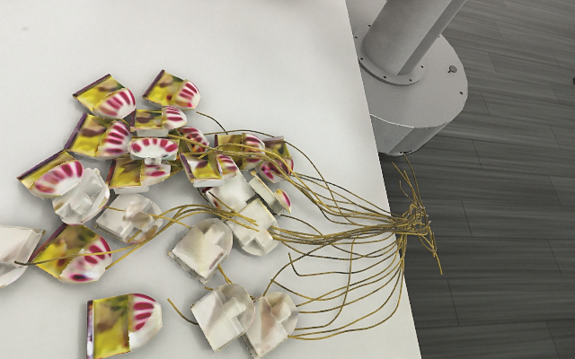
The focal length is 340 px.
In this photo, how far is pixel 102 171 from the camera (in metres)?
0.258

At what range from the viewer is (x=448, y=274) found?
1.168 m

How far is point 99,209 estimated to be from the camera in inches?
8.62

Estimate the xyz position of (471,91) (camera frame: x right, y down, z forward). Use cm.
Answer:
(90.3, -43.5, 165.4)

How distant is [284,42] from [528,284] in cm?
135.5

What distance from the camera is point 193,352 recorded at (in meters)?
0.223

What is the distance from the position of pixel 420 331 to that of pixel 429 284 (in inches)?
6.13

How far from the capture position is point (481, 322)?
112.0 centimetres

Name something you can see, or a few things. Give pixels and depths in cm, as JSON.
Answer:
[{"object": "small white ornament", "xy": [237, 311], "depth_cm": 21.3}]

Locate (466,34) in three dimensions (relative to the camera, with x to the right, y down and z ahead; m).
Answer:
(0.993, -0.804, 1.865)

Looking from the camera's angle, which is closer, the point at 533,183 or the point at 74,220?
the point at 74,220

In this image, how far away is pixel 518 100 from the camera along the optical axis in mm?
1727

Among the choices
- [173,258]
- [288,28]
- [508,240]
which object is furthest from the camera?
[508,240]

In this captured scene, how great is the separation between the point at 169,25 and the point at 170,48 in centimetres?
3.0

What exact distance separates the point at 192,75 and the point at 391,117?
71.9 centimetres

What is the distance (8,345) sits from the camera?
0.653 ft

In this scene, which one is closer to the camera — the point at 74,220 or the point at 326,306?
the point at 74,220

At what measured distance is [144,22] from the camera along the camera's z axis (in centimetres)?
33.3
